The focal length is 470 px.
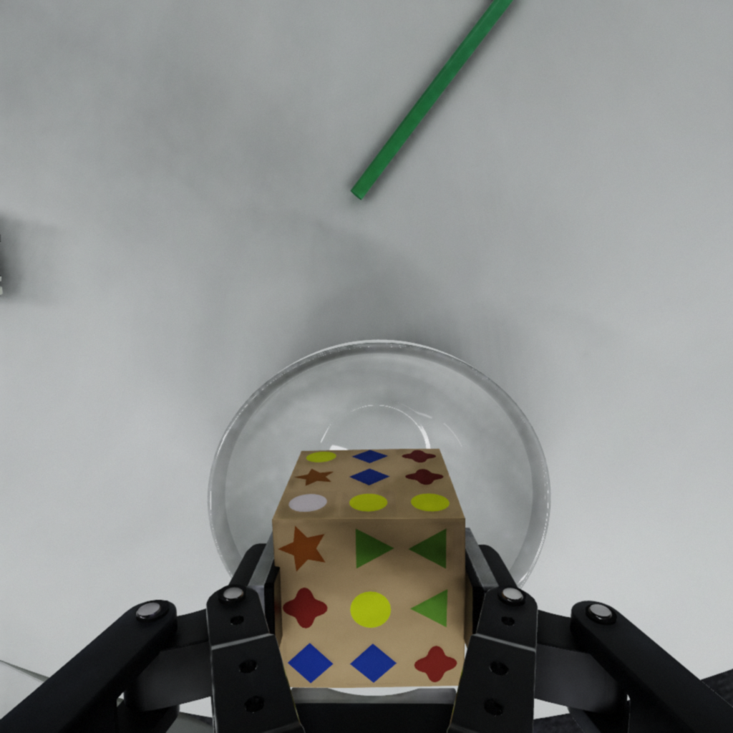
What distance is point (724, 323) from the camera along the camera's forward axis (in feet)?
0.904

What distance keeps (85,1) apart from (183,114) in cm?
7.2

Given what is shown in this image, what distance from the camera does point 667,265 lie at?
269 mm

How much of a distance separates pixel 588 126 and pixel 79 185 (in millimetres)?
281

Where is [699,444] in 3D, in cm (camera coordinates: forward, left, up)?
(28.9, -20.4, -4.8)

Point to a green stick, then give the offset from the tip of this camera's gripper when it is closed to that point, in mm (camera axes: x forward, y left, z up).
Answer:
(469, 41), offset (78, -52, 230)

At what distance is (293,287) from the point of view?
271mm

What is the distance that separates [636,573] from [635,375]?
13.1 centimetres

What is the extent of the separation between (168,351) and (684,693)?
0.269 m

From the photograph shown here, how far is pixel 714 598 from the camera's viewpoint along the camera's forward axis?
309 millimetres

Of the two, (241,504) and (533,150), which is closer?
(241,504)

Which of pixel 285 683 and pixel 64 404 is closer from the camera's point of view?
pixel 285 683

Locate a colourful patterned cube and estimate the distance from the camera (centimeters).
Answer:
[338,513], 13.1 centimeters

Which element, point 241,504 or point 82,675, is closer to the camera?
point 82,675

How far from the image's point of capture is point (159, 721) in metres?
0.104

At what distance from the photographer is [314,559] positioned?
130 millimetres

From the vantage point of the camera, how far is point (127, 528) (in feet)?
0.981

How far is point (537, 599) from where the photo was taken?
12.15 inches

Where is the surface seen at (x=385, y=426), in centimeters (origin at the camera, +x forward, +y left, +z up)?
(27.7, -1.1, -3.5)
